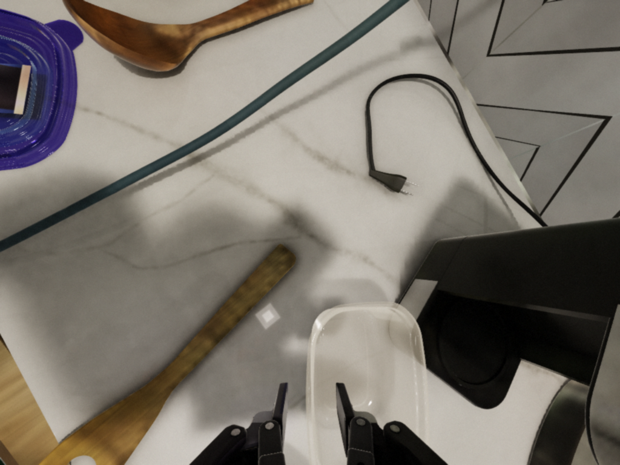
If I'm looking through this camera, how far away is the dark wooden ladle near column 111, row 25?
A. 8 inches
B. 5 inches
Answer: A.
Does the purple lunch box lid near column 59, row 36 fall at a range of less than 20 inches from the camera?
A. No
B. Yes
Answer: B.
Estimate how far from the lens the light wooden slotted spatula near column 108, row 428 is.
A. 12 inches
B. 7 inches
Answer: B.
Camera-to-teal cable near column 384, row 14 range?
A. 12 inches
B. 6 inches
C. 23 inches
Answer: B.
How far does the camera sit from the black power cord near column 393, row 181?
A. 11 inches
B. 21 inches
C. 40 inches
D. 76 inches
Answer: A.
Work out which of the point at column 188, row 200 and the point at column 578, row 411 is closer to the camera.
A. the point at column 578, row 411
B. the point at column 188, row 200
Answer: B.
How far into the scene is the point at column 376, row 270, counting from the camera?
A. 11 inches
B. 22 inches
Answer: A.
